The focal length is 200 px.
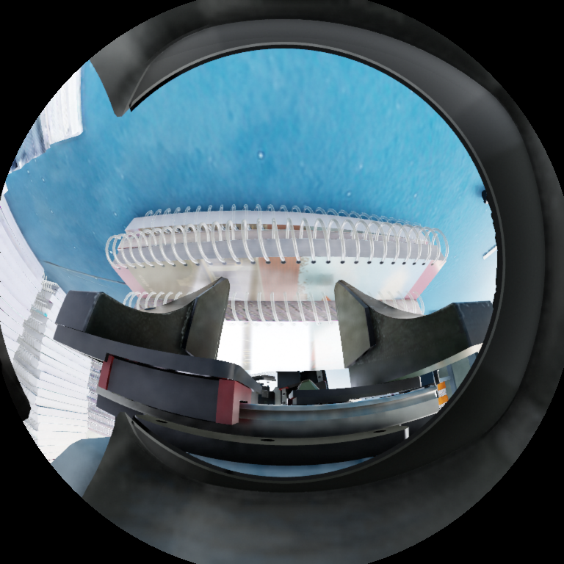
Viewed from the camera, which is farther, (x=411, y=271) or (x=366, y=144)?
(x=411, y=271)

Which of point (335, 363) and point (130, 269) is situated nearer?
point (130, 269)

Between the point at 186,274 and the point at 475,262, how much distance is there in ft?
1.253

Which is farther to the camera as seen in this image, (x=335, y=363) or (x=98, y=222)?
(x=335, y=363)

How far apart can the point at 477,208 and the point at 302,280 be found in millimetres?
222

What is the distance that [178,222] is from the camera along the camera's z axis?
0.503 ft

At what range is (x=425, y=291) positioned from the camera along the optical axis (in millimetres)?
271

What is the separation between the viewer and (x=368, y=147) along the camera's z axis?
11.8 centimetres

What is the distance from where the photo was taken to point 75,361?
0.295 metres

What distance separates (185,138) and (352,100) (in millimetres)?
121

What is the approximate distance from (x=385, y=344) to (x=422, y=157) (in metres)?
0.153

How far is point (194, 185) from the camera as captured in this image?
14.4cm

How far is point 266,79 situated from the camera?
3.24 inches

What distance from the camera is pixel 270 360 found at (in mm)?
284

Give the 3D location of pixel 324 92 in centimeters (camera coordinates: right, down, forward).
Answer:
(2.7, -12.3, 8.9)

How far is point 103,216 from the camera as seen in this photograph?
0.503 ft

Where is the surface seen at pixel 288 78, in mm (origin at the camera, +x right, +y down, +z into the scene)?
(4, -128, 82)
